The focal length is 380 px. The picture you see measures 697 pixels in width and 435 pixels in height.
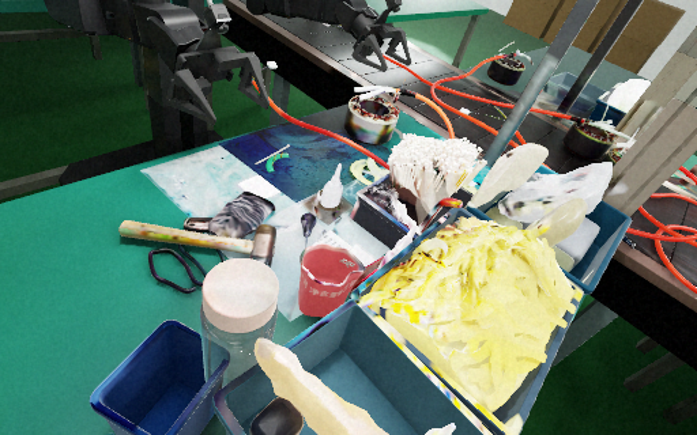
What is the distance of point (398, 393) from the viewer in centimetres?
44.5

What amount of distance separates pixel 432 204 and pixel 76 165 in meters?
1.294

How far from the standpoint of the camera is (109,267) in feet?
1.675

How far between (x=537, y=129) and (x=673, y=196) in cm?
39.3

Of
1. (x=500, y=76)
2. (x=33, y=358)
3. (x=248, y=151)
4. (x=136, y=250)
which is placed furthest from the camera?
(x=500, y=76)

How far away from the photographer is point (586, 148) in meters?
1.078

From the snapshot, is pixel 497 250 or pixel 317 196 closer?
pixel 497 250

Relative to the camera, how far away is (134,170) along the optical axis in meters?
0.651

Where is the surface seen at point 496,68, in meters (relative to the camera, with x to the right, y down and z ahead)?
(0.532, -0.537, 1.383)

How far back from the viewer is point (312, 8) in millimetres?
956

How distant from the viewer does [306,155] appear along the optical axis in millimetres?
798

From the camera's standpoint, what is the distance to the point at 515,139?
1091 millimetres

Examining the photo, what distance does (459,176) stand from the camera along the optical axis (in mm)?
594

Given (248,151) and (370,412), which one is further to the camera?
(248,151)

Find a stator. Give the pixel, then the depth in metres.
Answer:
(590, 147), 1.071 metres

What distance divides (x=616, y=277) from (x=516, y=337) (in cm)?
56.5

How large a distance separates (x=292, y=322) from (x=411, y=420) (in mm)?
189

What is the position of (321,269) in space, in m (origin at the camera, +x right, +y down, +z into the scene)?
(-0.038, 0.076, 0.554)

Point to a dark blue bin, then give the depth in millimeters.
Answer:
[127, 400], 348 millimeters
